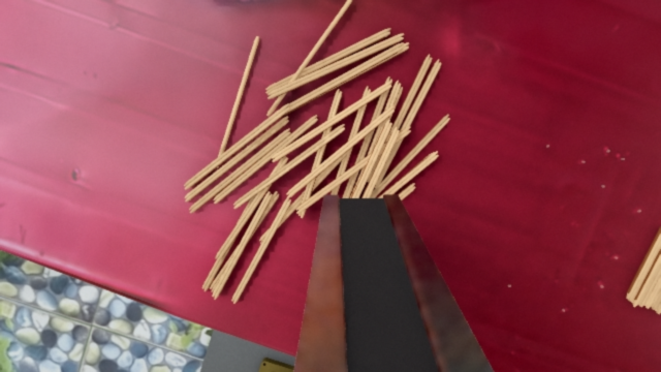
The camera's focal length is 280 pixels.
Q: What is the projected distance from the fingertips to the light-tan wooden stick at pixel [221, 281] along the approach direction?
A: Still 0.8 inches.
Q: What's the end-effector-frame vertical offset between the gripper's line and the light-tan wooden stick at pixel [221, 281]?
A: Moving 1.7 inches down aligns it.
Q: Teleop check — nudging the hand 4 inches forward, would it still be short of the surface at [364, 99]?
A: No.
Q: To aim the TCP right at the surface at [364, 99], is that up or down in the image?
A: It has to go up to point at the surface at [364, 99].
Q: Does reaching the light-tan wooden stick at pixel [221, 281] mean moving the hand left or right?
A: I'm going with left.
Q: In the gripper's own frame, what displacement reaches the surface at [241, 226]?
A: In the gripper's own frame, the offset from the fingertips to the surface at [241, 226] is 1.9 inches left, 0.8 inches down and 1.2 inches forward.
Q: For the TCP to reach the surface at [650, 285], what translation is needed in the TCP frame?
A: The fingertips need to go 5.2 inches right, 1.8 inches down and 0.8 inches forward.
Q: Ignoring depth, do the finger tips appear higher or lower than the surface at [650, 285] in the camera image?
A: The finger tips are higher in the camera image.
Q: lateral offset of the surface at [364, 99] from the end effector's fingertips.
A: Best guess: 0.2 inches right.
